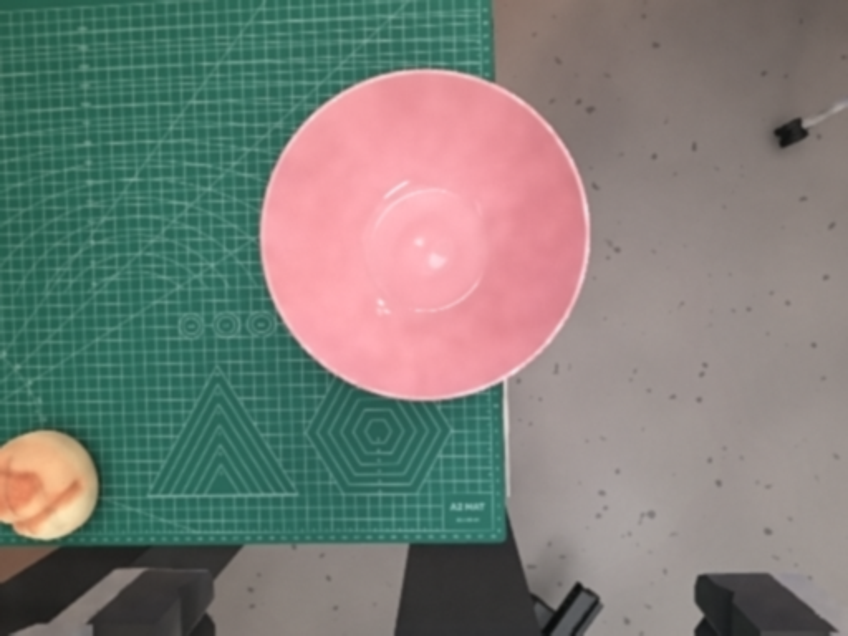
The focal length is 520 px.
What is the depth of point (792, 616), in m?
0.069
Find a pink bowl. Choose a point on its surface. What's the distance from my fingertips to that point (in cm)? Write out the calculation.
Where the fingertips would meet: at (450, 609), depth ≈ 8.7 cm
Pink bowl: at (426, 255), depth ≈ 41.0 cm
Forward = object depth - fingertip depth = 41.0 - 8.7 = 32.3 cm
Right of the fingertips ≈ -0.2 cm
Down from the fingertips ≈ -9.7 cm
Straight-line distance = √(forward² + right² + down²) = √(32.3² + (-0.2)² + (-9.7)²) = 33.7 cm
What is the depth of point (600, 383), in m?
1.176
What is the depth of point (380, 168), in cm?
39.2
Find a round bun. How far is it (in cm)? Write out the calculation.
Location: (33, 452)
Opposite edges: (48, 430), (48, 538)
Size in pixels = 538 - 430 = 108 px
Physical size ≈ 8.1 cm
Depth = focal length · physical size / size in pixels = 520 · 8.1 / 108 = 39.0 cm
